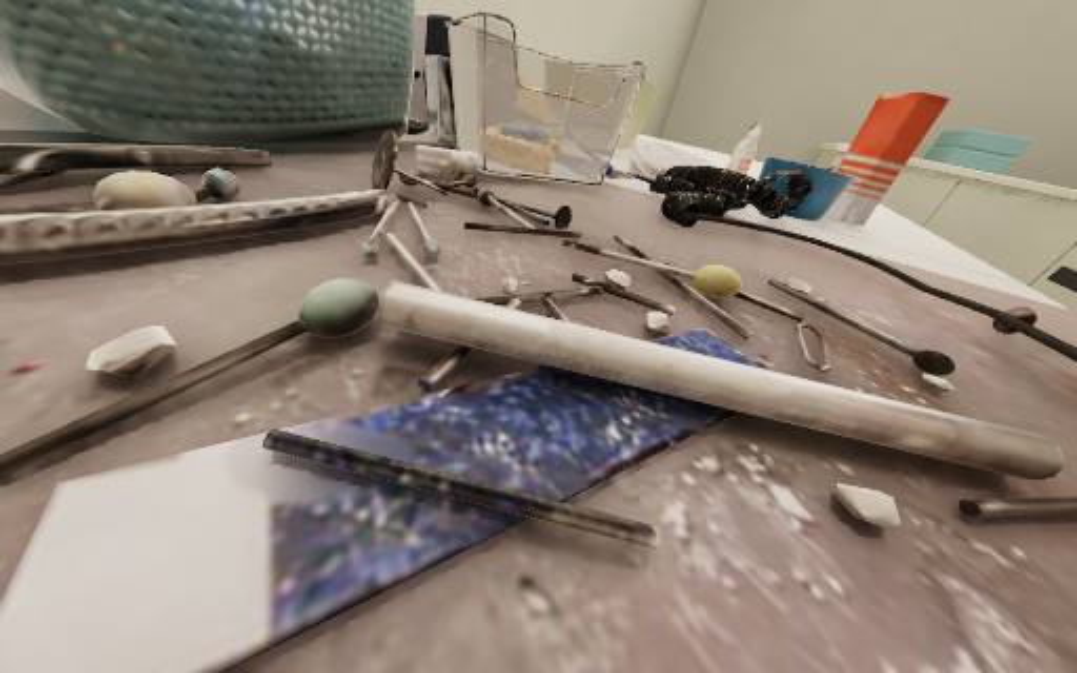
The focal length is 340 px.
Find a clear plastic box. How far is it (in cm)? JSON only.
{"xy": [522, 133], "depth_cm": 17.8}
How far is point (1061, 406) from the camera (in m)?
0.087
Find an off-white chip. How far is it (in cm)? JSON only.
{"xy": [865, 503], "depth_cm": 4.7}
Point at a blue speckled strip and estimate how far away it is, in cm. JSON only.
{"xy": [268, 575], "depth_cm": 3.1}
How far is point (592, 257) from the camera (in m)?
0.115
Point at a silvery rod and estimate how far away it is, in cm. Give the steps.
Position in the image: (421, 318)
Edge pixels: (378, 300), (1064, 464)
Span in the image = √((1064 − 378)² + (464 − 300)²) = 705 px
Real span ≈ 11.4 cm
Depth = focal length × real span / span in the image = 340 × 11.4 / 705 = 5.5 cm
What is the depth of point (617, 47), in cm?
120.2
